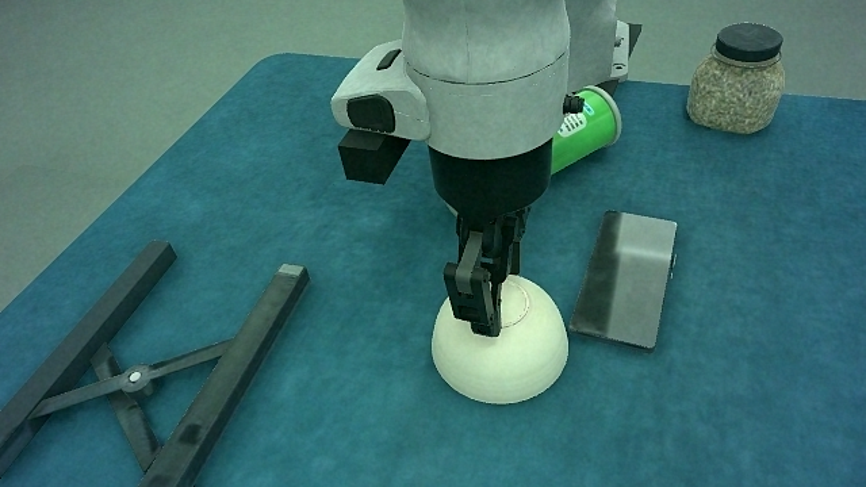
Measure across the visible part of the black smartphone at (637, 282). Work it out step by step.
Real span ≈ 7.1 cm
Edge pixels: (586, 270), (666, 289)
Apparent span = sqrt((666 - 586)^2 + (289 - 270)^2) = 82 px
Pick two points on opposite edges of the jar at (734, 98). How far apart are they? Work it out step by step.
Real span ≈ 8.1 cm
Edge pixels: (729, 132), (741, 60)
Apparent span = sqrt((741 - 729)^2 + (132 - 60)^2) = 73 px
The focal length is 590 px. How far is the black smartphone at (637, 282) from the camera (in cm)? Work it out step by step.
Depth = focal length * real span / apparent span = 590 * 7.1 / 82 = 51.1 cm
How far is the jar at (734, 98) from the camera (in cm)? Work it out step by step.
Depth = focal length * real span / apparent span = 590 * 8.1 / 73 = 65.5 cm
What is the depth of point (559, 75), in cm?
29.9
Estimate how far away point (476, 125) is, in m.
0.30
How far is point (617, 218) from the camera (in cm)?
58.7
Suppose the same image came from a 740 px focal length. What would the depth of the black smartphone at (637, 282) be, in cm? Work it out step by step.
Depth = focal length * real span / apparent span = 740 * 7.1 / 82 = 64.1 cm
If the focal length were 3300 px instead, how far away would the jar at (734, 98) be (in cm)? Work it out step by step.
Depth = focal length * real span / apparent span = 3300 * 8.1 / 73 = 366.2 cm
